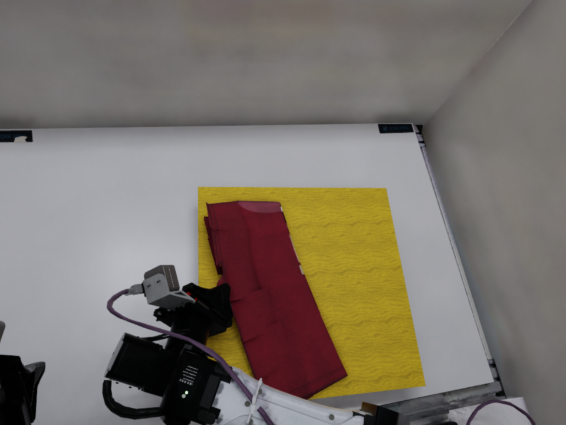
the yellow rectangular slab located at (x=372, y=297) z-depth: 78 centimeters
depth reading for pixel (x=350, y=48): 79 centimeters
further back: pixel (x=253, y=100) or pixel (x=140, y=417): pixel (x=253, y=100)
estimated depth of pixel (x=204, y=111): 90 centimeters
